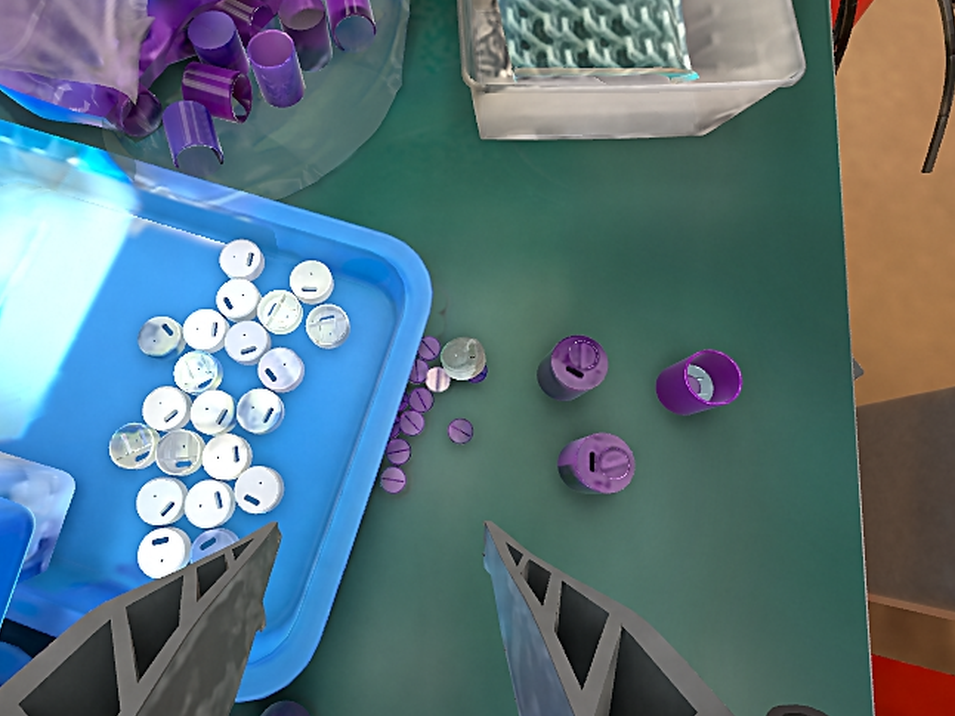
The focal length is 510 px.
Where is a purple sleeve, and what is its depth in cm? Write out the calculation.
Pixel: (216, 99)
Opposite edges: (182, 84), (252, 100)
Span in the image = sqrt((252 - 182)**2 + (100 - 84)**2) = 72 px
True span ~ 4.0 cm
Depth = focal length * true span / span in the image = 510 * 4.0 / 72 = 28.3 cm
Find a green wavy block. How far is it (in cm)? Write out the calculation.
Pixel: (587, 27)
Opposite edges: (504, 34), (685, 34)
Span in the image = 685 - 504 = 181 px
True span ~ 11.3 cm
Depth = focal length * true span / span in the image = 510 * 11.3 / 181 = 31.8 cm
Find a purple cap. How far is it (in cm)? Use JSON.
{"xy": [677, 386], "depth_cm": 24.9}
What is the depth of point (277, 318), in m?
0.275
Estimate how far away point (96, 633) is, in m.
0.070
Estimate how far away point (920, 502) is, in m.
0.275
